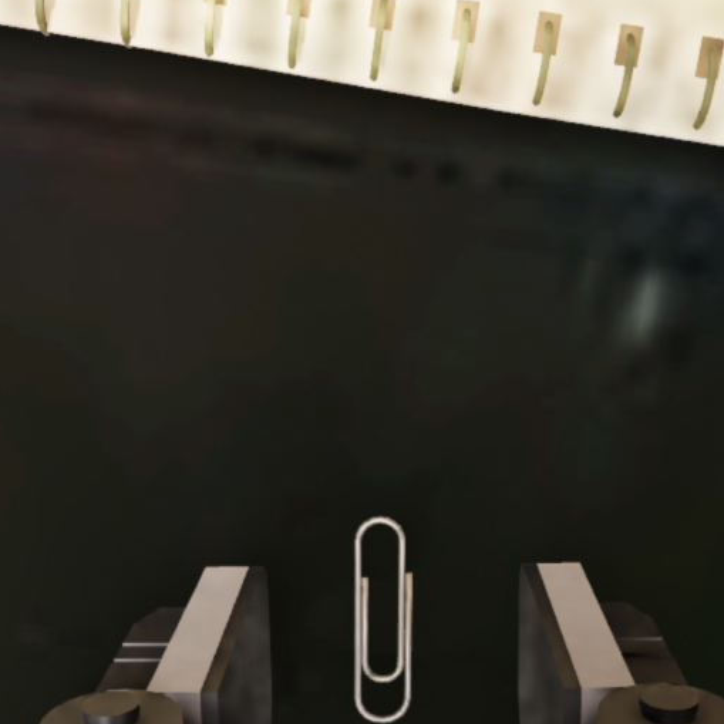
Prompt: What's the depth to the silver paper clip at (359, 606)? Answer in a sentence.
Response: The image puts the silver paper clip at (359, 606) at a depth of 16.6 centimetres.

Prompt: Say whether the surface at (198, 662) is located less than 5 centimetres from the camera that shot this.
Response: no

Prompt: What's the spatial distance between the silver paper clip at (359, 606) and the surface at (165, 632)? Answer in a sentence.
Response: Going straight from the silver paper clip at (359, 606) to the surface at (165, 632) covers 3.0 centimetres.

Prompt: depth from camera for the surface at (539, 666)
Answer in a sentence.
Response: The surface at (539, 666) is at a depth of 13.6 centimetres.

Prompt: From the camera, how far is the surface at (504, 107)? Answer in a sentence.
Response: The surface at (504, 107) appears at a camera distance of 14.8 centimetres.

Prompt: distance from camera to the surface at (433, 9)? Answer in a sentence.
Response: In this image, the depth of the surface at (433, 9) is roughly 14.6 centimetres.

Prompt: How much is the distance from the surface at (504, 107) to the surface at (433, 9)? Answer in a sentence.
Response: The surface at (433, 9) lies at a distance from the surface at (504, 107) of about 1.3 centimetres.

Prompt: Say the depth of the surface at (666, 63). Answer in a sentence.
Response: The camera is separated from the surface at (666, 63) by 14.7 centimetres.

